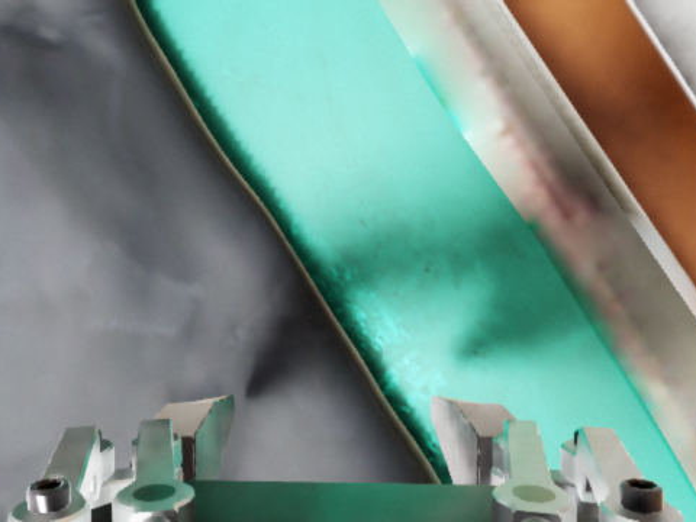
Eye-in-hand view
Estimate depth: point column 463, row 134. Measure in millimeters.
Point column 463, row 134 sits about 222 millimeters away.
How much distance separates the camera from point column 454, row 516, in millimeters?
Its depth is about 97 millimeters.
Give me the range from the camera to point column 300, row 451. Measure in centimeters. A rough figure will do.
Close to 20 centimeters.
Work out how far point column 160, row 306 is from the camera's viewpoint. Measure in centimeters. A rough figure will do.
Its depth is about 20 centimeters.
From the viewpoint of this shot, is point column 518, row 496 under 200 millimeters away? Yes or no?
Yes
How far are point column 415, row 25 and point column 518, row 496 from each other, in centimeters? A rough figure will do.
approx 17 centimeters
